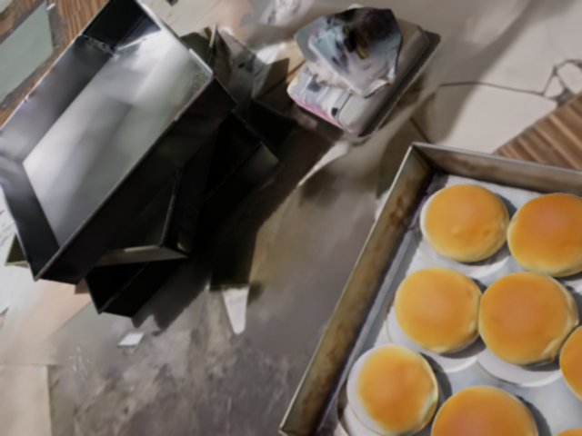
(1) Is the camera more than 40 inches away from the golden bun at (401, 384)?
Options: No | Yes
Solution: No
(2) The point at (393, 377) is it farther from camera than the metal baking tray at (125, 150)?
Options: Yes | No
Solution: No
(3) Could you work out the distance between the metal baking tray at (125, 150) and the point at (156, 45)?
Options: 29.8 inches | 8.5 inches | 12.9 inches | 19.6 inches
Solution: 8.5 inches
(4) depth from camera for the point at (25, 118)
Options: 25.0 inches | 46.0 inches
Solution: 46.0 inches
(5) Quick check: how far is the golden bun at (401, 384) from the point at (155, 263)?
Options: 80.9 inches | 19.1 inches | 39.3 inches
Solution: 19.1 inches
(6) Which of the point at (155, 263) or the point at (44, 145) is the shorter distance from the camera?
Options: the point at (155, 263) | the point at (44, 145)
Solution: the point at (155, 263)
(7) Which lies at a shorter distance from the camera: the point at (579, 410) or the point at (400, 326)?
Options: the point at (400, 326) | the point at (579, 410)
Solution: the point at (579, 410)
